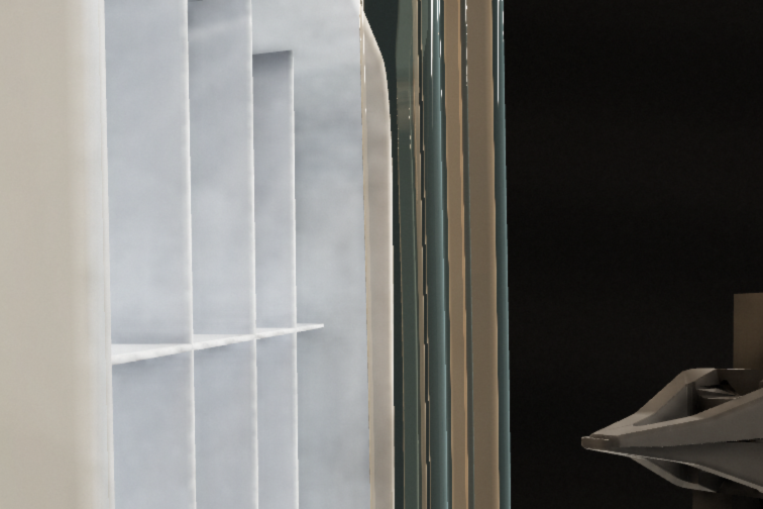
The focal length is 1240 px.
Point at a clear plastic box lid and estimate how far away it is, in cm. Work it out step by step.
Pixel: (417, 97)
Edge pixels: (368, 388), (509, 386)
Apparent span = sqrt((509 - 368)^2 + (388 - 386)^2) = 141 px
Physical span: about 1.1 cm
Distance from the camera = focal length * physical span / apparent span = 1240 * 1.1 / 141 = 9.7 cm
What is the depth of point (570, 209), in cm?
126.5
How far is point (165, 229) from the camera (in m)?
0.220
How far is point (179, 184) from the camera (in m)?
0.220
